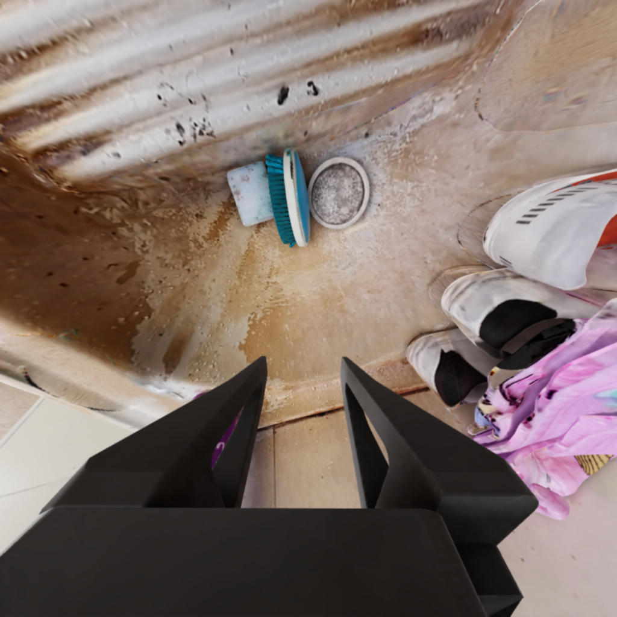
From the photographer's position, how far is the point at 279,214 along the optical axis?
0.931 ft

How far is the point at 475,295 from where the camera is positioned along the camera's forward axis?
6.80 inches

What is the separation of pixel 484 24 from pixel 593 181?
14.5cm

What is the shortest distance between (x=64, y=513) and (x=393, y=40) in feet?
0.94

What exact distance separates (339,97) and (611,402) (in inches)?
12.16

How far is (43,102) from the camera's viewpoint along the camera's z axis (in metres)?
0.14

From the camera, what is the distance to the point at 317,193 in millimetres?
301

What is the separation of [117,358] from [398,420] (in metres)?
0.28

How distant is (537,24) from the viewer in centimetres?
14.1

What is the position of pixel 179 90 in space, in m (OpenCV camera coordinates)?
(-0.099, -0.166, 0.145)

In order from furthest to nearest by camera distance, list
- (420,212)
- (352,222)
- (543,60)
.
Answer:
(352,222) → (420,212) → (543,60)

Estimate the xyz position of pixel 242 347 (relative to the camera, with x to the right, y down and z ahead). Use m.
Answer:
(-0.105, 0.062, 0.302)

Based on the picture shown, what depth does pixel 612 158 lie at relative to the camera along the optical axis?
0.439 feet

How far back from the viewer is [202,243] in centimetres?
30.4

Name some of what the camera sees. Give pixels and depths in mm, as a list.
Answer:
- blue oval scrubbing brush (287,218): 286 mm

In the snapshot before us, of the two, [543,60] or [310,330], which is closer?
[543,60]

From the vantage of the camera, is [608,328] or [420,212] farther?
[420,212]

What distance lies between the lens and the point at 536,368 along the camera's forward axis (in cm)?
13.2
